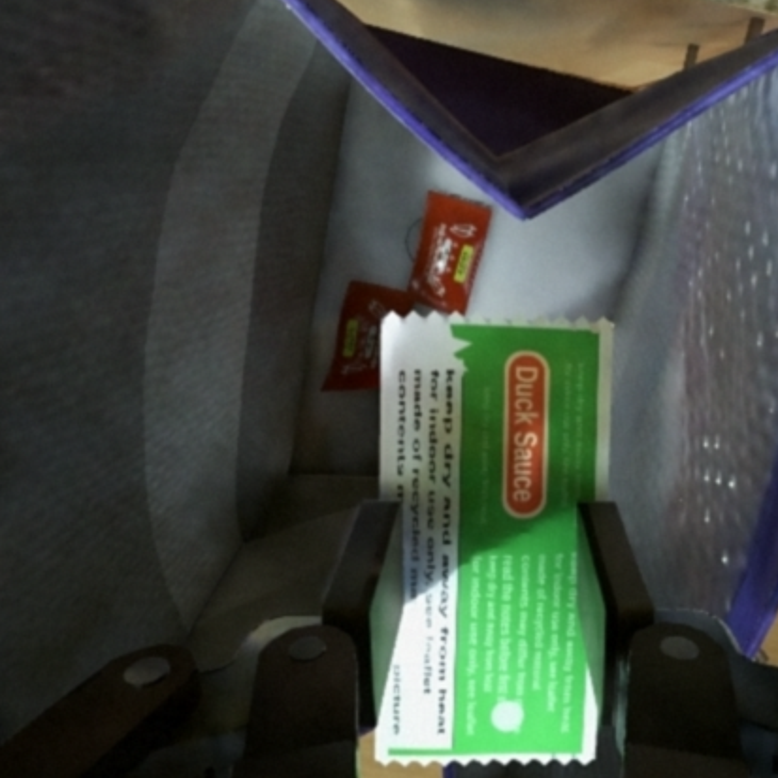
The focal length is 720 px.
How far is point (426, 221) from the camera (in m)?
0.492
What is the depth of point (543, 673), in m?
0.141
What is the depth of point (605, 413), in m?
0.136
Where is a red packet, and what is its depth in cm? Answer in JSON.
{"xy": [462, 228], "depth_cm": 49.1}
